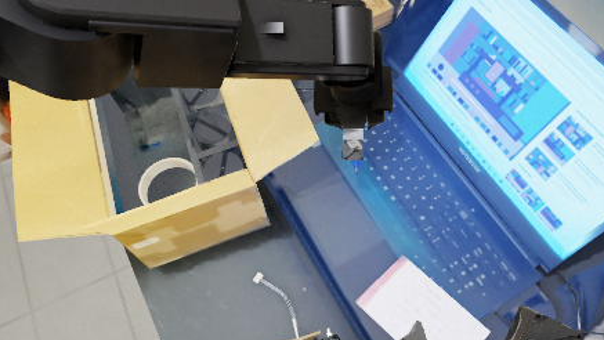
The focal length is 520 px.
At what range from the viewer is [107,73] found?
1.453 ft

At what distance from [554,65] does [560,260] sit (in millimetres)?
241

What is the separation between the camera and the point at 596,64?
56.9 cm

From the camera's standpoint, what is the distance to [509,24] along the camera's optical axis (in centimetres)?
64.3

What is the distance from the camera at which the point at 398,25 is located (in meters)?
0.866

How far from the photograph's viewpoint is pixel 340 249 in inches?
26.73

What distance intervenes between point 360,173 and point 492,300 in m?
0.241

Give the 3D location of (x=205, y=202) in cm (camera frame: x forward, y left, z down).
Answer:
(61.7, 11.4, 3.8)

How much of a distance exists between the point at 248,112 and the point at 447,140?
0.291 meters

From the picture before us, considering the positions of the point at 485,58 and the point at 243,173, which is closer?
the point at 243,173

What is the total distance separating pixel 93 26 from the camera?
0.386 metres

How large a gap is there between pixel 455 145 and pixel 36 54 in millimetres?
535

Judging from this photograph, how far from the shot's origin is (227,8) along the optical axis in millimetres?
421

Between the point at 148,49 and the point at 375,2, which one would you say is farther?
the point at 375,2

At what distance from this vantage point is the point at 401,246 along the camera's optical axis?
0.673 metres

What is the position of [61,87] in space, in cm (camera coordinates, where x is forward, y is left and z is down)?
(43.9, 19.9, -6.8)

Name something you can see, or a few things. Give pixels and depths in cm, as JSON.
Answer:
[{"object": "laptop", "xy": [535, 167], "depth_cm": 63.8}, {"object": "brown cardboard box", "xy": [57, 165], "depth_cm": 63.2}]

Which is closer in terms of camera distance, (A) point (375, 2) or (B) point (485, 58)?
(B) point (485, 58)
